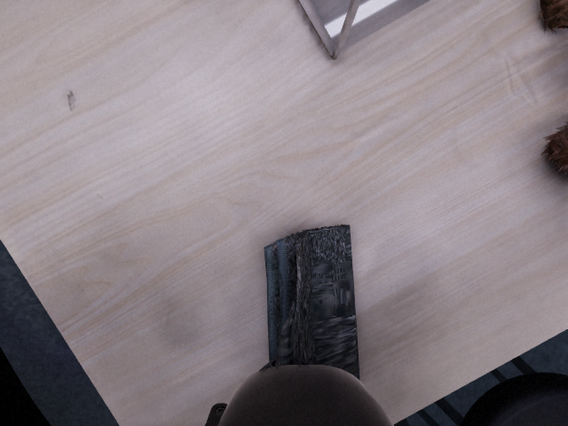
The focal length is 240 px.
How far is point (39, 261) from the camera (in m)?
0.203
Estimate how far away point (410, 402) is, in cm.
21.7
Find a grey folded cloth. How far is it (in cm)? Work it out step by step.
Position in the image: (324, 287)
Endpoints: (267, 307), (354, 301)
Apparent span = √((354 − 267)² + (307 − 301)²) = 87 px
Actual span ≈ 7.4 cm
Depth = focal length × actual span ÷ apparent span = 240 × 7.4 ÷ 87 = 20.4 cm
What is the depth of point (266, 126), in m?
0.201
